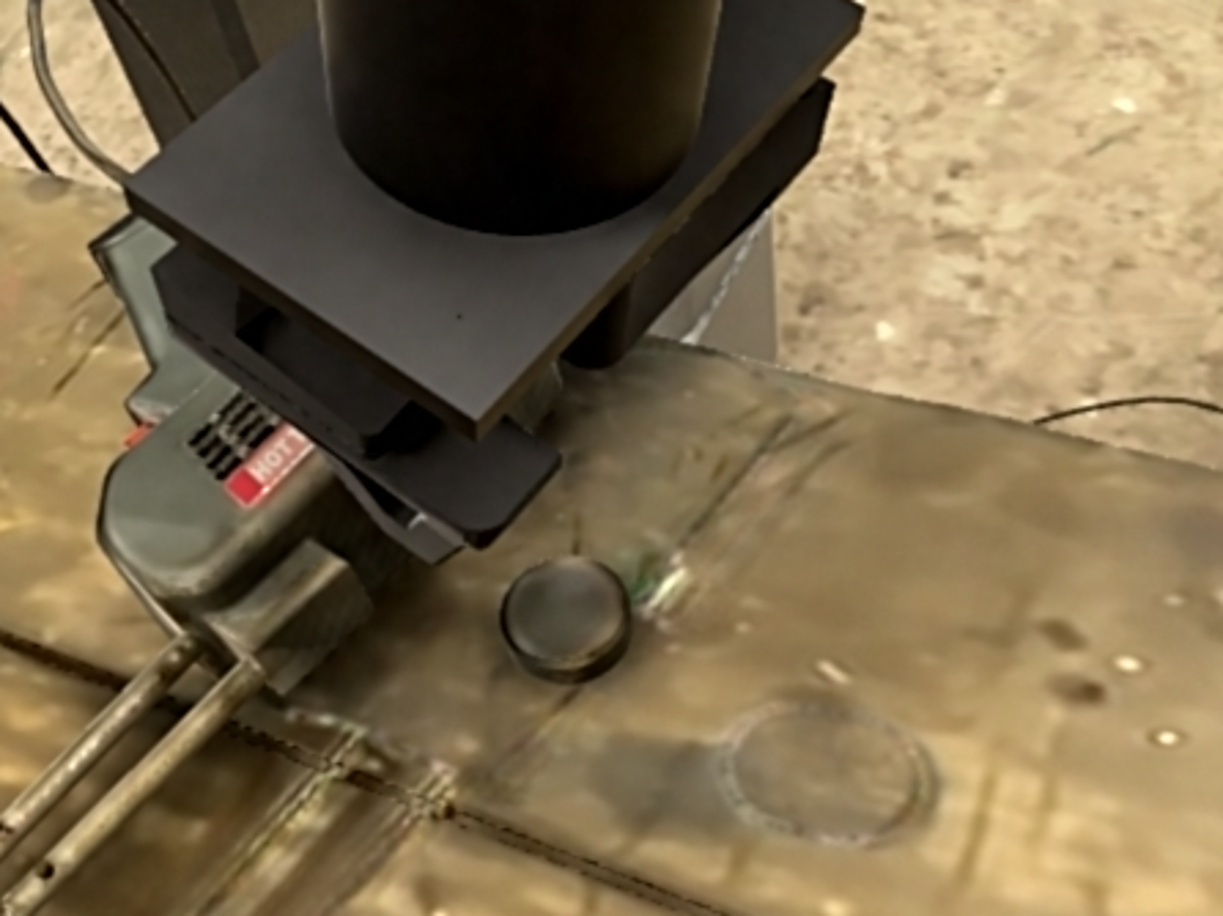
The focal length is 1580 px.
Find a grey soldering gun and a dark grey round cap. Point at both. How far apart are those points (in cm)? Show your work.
Grey soldering gun: pixel (248, 574), depth ≈ 35.5 cm
Dark grey round cap: pixel (552, 629), depth ≈ 37.6 cm
Gap across the image ≈ 6.9 cm
Depth gap = 37.6 − 35.5 = 2.1 cm
Distance = √(gap across the image² + depth gap²) = √(6.9² + 2.1²) = 7.2 cm
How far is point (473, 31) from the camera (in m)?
0.20
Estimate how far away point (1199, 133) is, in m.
1.68
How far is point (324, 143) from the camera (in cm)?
23.4
